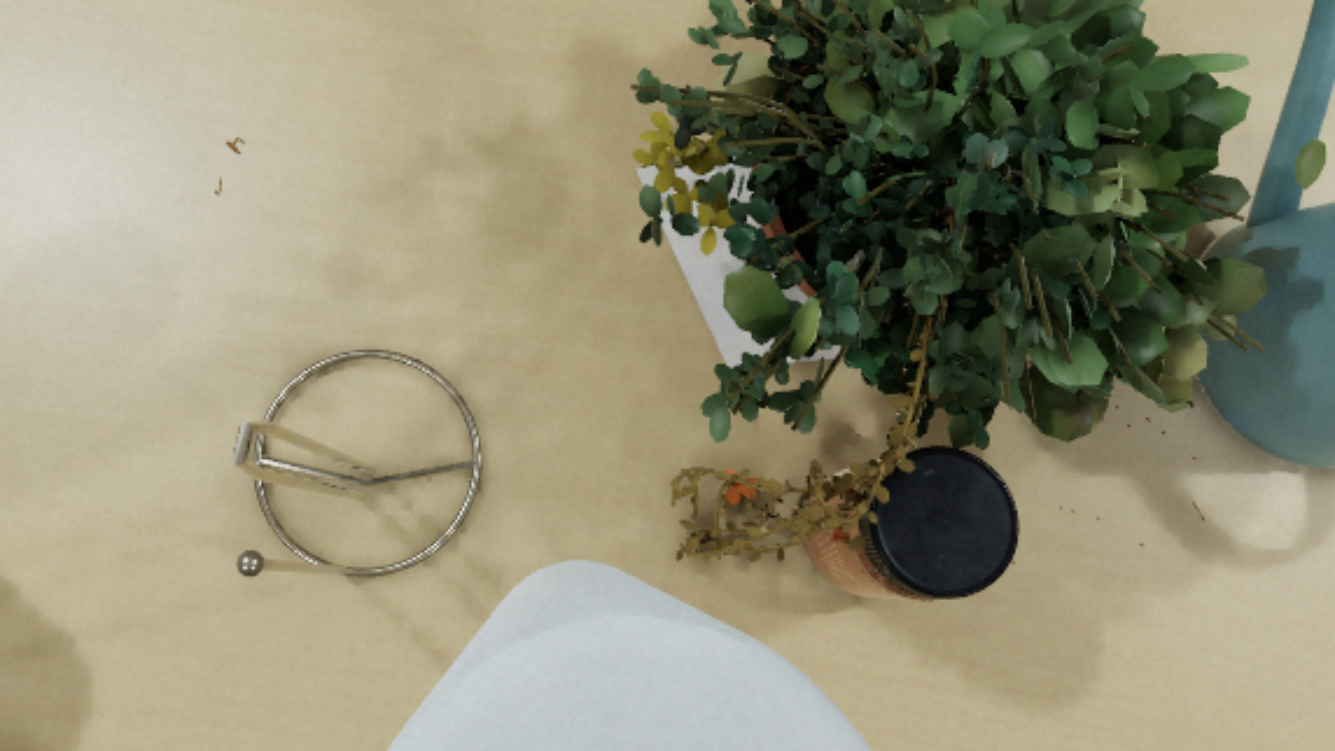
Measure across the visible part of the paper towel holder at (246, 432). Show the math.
Real size ≈ 13.2 cm
Edges: (355, 350), (355, 576)
Size in the image = 576 - 350 = 226 px
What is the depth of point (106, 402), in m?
0.662
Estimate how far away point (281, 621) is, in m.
0.639
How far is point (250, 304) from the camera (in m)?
0.676
